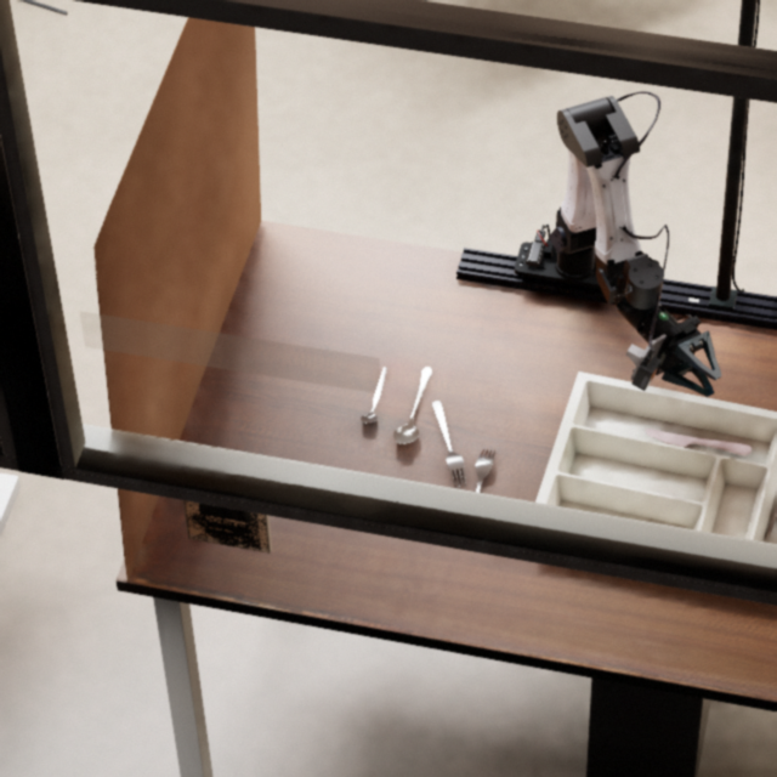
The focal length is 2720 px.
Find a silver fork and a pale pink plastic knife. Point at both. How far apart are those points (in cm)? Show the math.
Silver fork: at (458, 460), depth ≈ 437.7 cm
Pale pink plastic knife: at (663, 436), depth ≈ 441.3 cm
Offset in the image plane ≈ 33.6 cm
Depth offset = 441.3 - 437.7 = 3.6 cm
Total distance = √(offset in the image plane² + depth offset²) = √(33.6² + 3.6²) = 33.8 cm
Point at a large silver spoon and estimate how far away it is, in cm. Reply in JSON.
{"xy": [402, 436], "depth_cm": 442.7}
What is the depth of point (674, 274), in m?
5.66
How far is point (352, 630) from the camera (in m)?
4.21
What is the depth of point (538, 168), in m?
5.88
